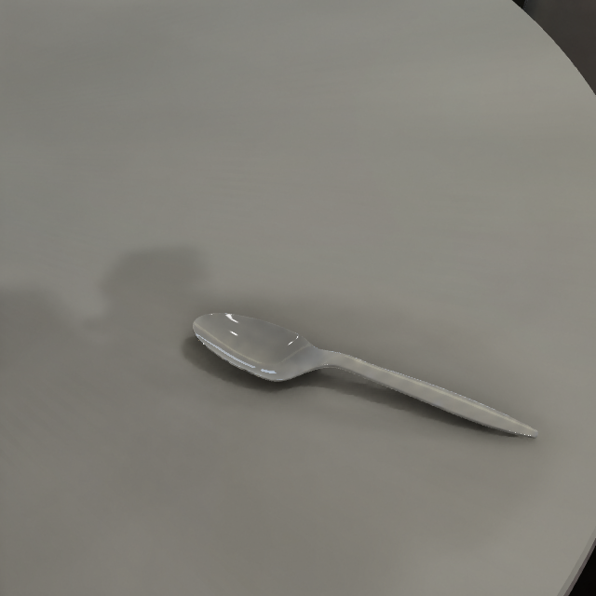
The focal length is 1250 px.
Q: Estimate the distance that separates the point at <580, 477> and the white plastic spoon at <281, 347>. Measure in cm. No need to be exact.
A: roughly 13 cm
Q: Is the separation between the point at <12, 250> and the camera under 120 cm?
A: yes
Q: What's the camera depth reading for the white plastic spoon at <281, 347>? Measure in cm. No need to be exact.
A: Approximately 52 cm.
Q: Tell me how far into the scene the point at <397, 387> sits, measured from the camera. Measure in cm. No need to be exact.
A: It's roughly 49 cm from the lens.
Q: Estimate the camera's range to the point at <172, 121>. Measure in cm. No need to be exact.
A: That's 65 cm.
